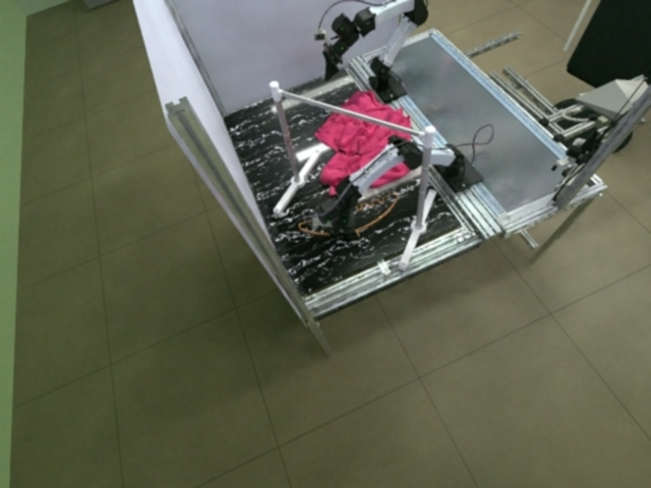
<question>Tell me the distance between the point at <565, 333> and the point at <314, 161>. (in meters) Leave out the unit.</question>
<answer>1.58</answer>
<question>Which one is less deep in the scene, the point at <565, 333> or the point at <314, 161>?</question>
<answer>point at <314, 161></answer>
<question>Depth check: is the point at <369, 285> in front of the point at <643, 424> from the camera's point of view? Yes or no?</question>
<answer>Yes</answer>
<question>What's the distance between the point at <369, 285> and the point at <415, 483>? (in meters) Leave out the unit.</question>
<answer>1.03</answer>
<question>Find the depth of the point at <320, 193>. (in meters) Leave out the unit.</question>
<answer>1.51</answer>
<question>Need depth of the point at <415, 483> from the camera. (in meters) Leave out the unit.</question>
<answer>1.61</answer>
